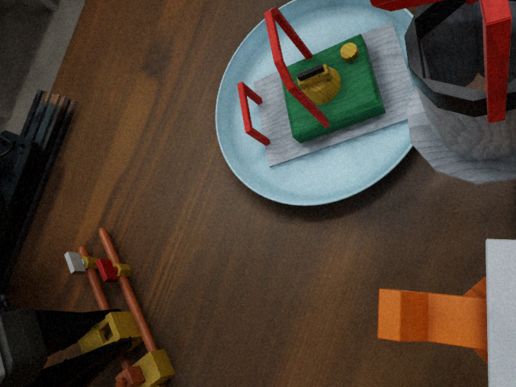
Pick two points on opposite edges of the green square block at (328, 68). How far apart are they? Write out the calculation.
True size ≈ 13.3 cm
Edge pixels: (239, 98), (400, 44)
Size in the image = sqrt((400 - 239)^2 + (98 - 44)^2) = 170 px
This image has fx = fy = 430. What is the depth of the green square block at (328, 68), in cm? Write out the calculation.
Distance from the camera = focal length * true size / size in the image = 430 * 13.3 / 170 = 33.6 cm
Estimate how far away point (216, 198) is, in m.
0.40
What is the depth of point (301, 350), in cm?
33.0
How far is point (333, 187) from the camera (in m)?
0.34
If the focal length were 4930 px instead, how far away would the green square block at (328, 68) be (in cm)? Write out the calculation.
Distance from the camera = focal length * true size / size in the image = 4930 * 13.3 / 170 = 385.7 cm
